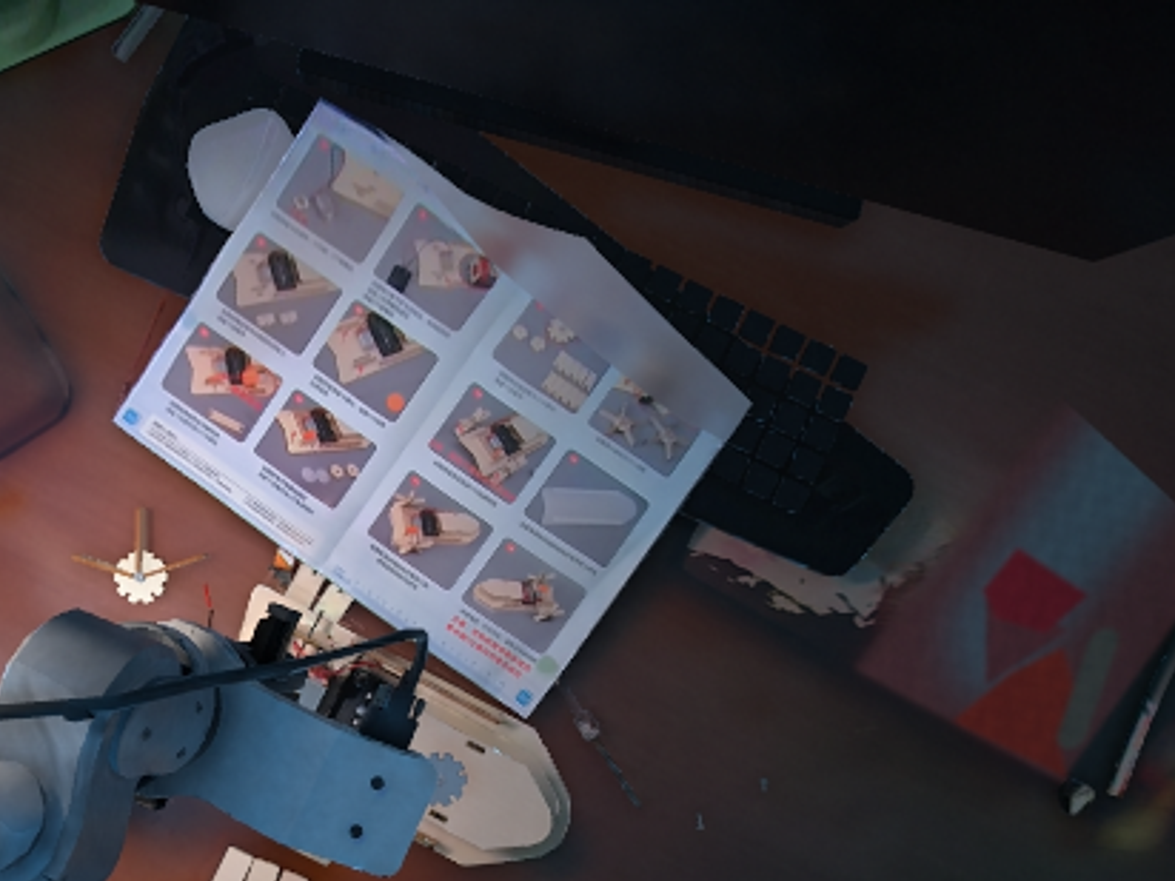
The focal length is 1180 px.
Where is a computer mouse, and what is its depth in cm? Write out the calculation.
Location: (223, 186)
Endpoints: (199, 207), (263, 108)
Apparent size = √((263 - 199)² + (207 - 108)²) = 118 px
Actual size ≈ 6.3 cm
Distance = focal length × actual size / apparent size = 1180 × 6.3 / 118 = 63.0 cm
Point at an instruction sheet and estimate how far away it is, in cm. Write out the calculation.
Location: (474, 511)
Endpoints: (222, 248), (652, 546)
Apparent size = √((652 - 222)² + (546 - 248)²) = 523 px
Actual size ≈ 28.3 cm
Distance = focal length × actual size / apparent size = 1180 × 28.3 / 523 = 63.9 cm
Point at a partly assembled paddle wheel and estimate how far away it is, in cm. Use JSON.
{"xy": [138, 568], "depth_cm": 64.2}
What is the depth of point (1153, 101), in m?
0.418
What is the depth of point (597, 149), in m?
0.645
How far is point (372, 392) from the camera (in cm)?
63.6
